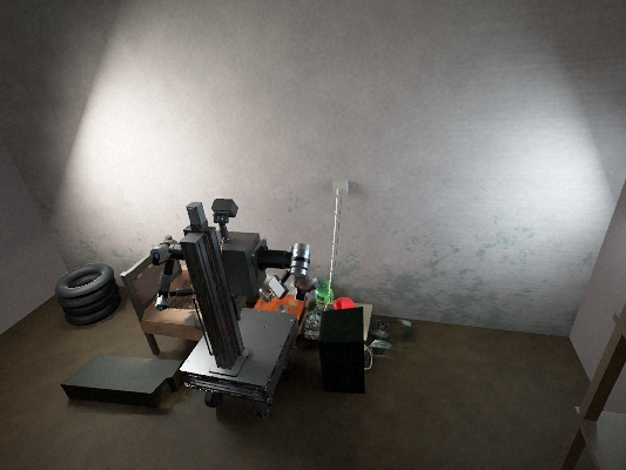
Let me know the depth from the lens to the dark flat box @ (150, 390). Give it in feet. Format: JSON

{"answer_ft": 6.9}

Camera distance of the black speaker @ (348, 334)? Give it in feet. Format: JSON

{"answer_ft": 6.5}

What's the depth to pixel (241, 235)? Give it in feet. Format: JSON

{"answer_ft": 6.0}

